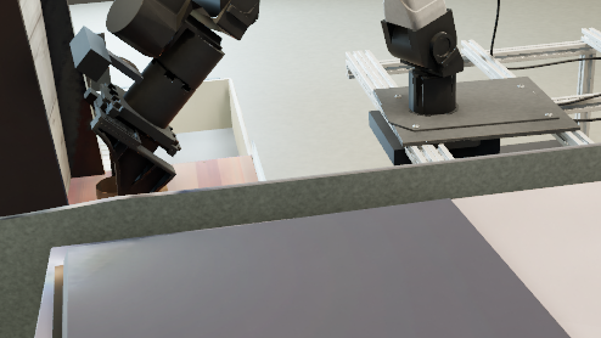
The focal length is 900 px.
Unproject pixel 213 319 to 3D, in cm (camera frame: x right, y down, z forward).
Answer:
(-5.6, 9.7, 58.4)

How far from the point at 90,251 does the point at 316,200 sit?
0.637ft

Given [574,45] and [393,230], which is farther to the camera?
[574,45]

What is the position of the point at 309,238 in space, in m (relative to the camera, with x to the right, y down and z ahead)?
(0.007, 0.052, 0.673)

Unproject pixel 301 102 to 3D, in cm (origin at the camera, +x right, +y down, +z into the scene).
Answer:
(0.2, -21.8, 295.7)

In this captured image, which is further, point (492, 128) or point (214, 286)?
point (492, 128)

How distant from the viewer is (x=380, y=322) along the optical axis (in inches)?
22.46

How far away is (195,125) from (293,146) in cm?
105.9

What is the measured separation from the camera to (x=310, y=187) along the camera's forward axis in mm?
752

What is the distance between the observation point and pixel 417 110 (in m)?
1.17

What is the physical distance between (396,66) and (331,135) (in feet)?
4.04

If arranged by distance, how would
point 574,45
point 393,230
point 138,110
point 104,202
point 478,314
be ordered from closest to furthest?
point 478,314, point 393,230, point 104,202, point 138,110, point 574,45

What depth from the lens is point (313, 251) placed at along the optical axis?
65.6 cm

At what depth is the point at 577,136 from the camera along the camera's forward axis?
44.06 inches

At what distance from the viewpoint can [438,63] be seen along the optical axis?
1.12m

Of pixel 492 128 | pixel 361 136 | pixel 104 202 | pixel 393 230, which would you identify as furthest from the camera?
pixel 361 136

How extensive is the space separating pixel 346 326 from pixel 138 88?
46.2cm

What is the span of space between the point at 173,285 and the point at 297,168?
1.87 meters

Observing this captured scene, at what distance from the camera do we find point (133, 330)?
0.58 metres

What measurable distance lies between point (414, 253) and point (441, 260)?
2.1 centimetres

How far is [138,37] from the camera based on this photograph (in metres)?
0.89

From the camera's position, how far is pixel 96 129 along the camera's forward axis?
35.44 inches

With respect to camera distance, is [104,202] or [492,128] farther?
[492,128]
